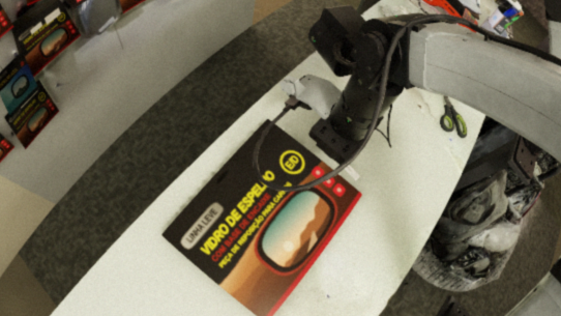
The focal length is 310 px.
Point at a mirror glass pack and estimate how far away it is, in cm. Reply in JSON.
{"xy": [258, 263], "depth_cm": 41.7}
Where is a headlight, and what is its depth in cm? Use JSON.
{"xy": [484, 198], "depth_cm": 91.4}
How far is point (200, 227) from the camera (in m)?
0.42
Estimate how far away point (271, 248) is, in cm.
42.4
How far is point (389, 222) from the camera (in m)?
0.47
